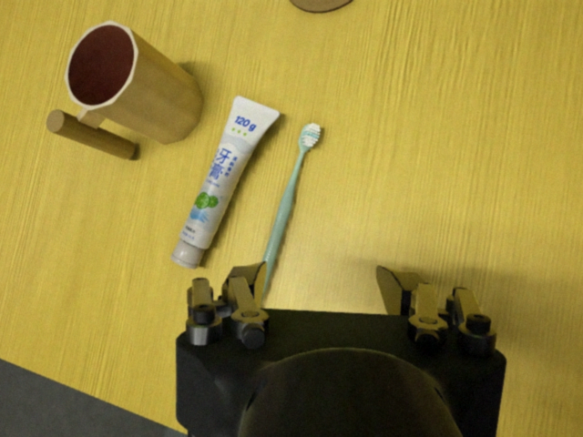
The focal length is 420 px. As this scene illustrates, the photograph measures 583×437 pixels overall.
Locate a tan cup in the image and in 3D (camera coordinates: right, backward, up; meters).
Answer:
(140, 84), at (-0.130, -0.362, 0.116)

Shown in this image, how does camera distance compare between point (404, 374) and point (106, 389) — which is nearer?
point (404, 374)

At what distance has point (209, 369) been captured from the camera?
4.19 inches

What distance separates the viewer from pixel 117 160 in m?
0.482

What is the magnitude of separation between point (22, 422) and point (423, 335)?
1.780 m

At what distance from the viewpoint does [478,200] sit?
339 mm

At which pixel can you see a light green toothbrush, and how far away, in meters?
(306, 139), 0.381 meters

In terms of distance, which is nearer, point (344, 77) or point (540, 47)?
point (540, 47)

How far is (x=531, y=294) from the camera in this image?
317 millimetres

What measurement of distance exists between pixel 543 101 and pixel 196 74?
33.7cm

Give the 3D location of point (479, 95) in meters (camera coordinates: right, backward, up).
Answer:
(0.159, -0.350, 0.104)

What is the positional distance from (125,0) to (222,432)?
55.0cm

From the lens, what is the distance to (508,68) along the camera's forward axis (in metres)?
0.345

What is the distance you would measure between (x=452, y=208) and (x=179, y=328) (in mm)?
285

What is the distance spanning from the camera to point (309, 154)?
398mm

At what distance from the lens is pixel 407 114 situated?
0.370m

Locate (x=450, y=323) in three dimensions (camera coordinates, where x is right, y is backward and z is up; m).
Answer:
(0.061, -0.159, -0.040)

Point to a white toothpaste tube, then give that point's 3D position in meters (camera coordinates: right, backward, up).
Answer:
(238,137), at (-0.050, -0.392, 0.077)

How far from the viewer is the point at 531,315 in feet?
1.035

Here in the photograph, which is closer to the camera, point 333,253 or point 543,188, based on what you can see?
point 543,188
